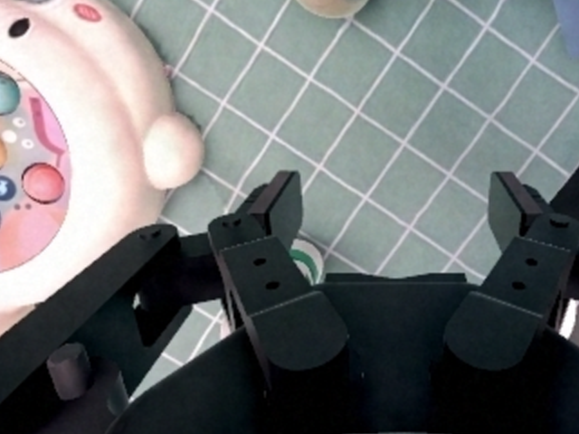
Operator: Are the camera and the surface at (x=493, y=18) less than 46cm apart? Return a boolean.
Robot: True
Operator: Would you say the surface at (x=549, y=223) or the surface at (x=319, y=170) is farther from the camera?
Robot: surface at (x=319, y=170)
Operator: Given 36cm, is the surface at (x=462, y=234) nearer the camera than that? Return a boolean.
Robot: True
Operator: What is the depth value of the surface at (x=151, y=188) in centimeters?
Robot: 30
